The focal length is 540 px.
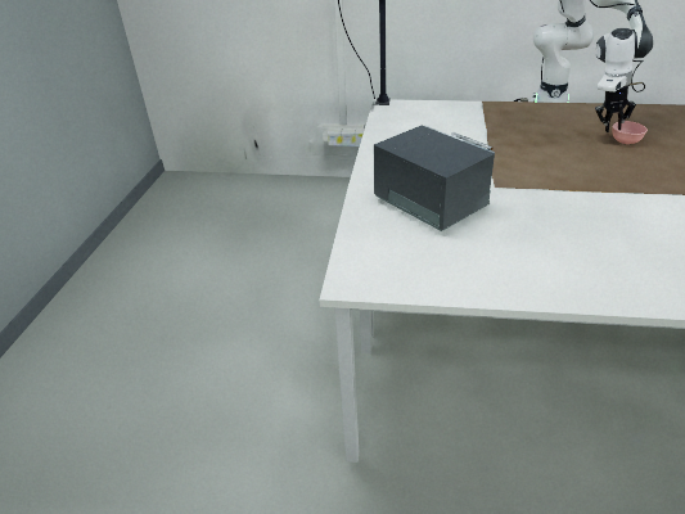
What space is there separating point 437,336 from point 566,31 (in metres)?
1.408

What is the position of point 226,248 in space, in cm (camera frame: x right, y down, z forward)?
(-60.3, -4.4, 287.7)

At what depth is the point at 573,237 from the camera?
5.039 feet

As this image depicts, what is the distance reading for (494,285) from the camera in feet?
4.532

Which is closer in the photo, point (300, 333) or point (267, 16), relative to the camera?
point (300, 333)

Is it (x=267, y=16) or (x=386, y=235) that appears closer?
(x=386, y=235)

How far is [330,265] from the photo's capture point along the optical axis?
4.873 feet

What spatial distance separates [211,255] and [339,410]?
1209 mm

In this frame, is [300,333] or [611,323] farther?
[300,333]

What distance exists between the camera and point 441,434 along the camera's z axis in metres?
1.899

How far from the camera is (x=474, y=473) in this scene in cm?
177.4

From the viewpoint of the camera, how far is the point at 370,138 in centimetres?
213.4

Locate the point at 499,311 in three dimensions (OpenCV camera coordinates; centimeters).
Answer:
(38.2, 13.3, 131.3)

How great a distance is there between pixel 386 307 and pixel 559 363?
3.672ft

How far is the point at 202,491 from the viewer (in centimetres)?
178.3

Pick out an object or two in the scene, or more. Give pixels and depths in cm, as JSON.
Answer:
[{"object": "oven", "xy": [458, 167], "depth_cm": 150.1}, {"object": "pink bowl", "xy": [625, 135], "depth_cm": 194.8}]

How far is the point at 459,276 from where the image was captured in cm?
141.8

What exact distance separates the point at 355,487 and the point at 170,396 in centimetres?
80.7
